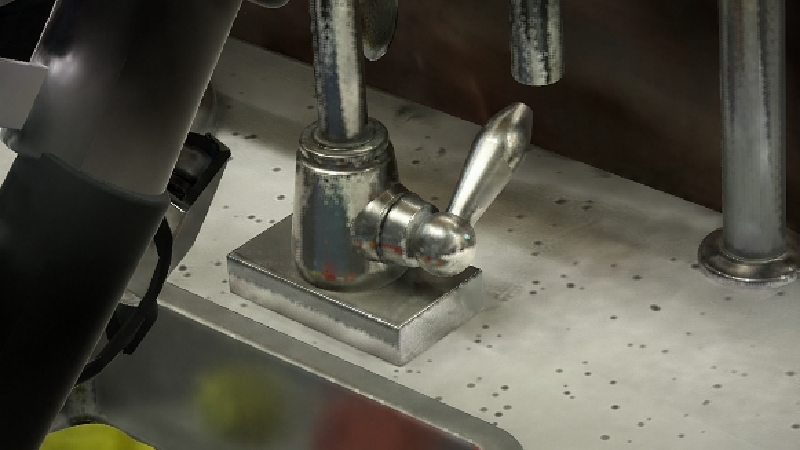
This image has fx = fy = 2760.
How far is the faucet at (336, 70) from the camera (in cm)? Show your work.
True span ≈ 1.9 cm
Endpoints: (314, 72), (364, 69)
Apparent span = √((364 − 314)² + (72 − 69)²) = 50 px
Distance from the camera = focal length × true span ÷ apparent span = 2760 × 1.9 ÷ 50 = 104.9 cm
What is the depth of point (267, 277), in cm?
107.5
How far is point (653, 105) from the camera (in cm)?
112.5
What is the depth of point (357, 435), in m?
1.038
